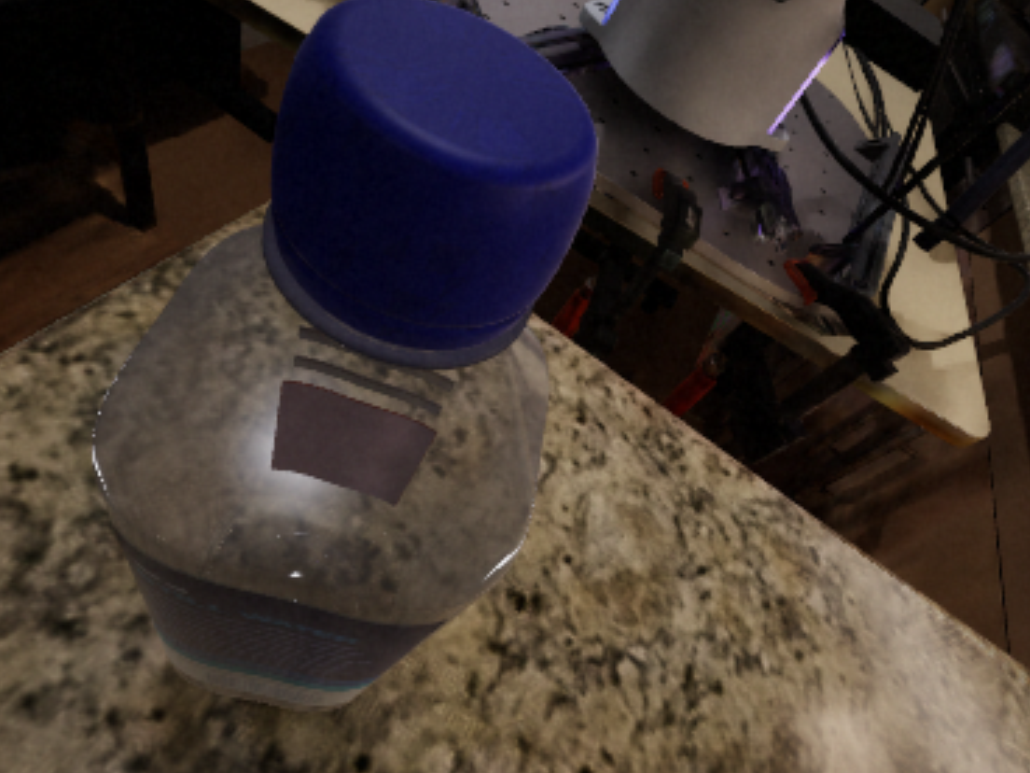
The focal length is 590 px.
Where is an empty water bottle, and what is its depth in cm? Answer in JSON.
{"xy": [314, 449], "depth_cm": 6.8}
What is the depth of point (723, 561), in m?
0.270
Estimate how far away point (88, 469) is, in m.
0.189
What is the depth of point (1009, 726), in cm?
28.4
